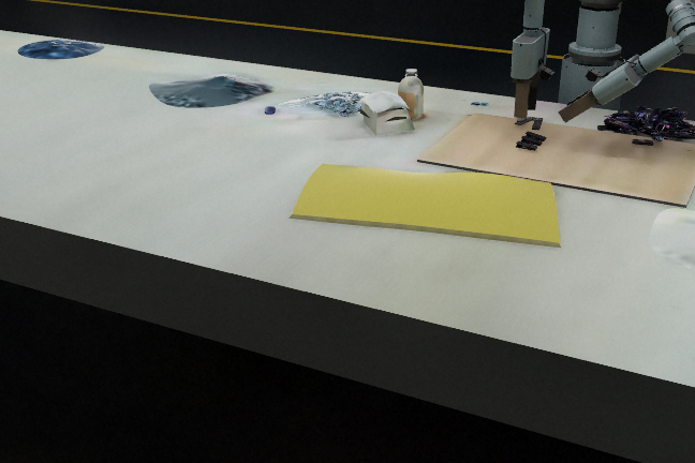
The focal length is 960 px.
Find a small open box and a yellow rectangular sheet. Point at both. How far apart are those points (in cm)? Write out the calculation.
Small open box: at (382, 110), depth ≈ 232.4 cm
Yellow rectangular sheet: at (351, 194), depth ≈ 195.0 cm
Difference across the image ≈ 23.7 cm
Depth difference = 232.4 - 195.0 = 37.4 cm
Distance = √(difference across the image² + depth difference²) = √(23.7² + 37.4²) = 44.3 cm
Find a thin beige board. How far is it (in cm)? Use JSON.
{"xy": [570, 168], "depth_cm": 209.0}
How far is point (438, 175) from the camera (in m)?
2.04
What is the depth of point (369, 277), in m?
1.66
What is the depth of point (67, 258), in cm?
187.5
